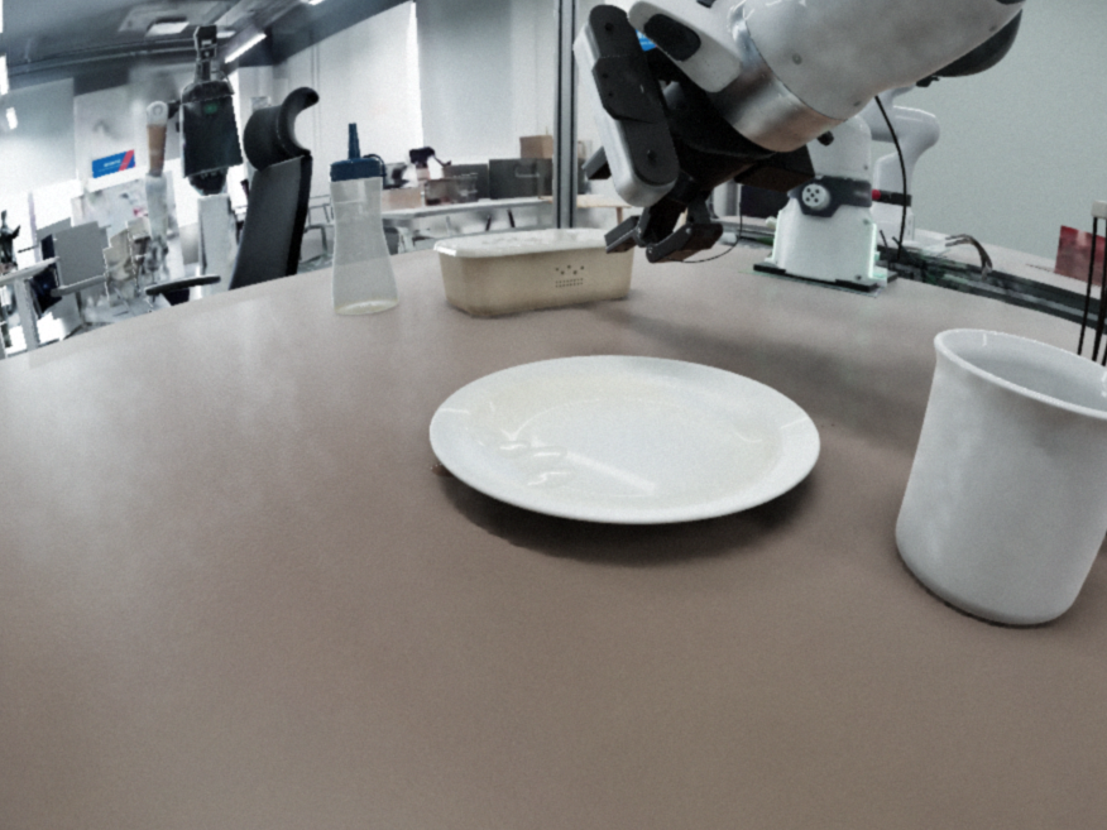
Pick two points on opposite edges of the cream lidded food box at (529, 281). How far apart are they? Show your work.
Actual size: about 19.1 cm
Opposite edges: (443, 284), (631, 278)
Apparent size = sqrt((631 - 443)^2 + (284 - 278)^2) = 188 px
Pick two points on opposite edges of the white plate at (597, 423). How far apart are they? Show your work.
Actual size: about 17.8 cm
Opposite edges: (429, 432), (819, 447)
Apparent size = sqrt((819 - 429)^2 + (447 - 432)^2) = 390 px
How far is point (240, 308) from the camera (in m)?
0.66
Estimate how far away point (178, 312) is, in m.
0.69
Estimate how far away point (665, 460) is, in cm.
27.5
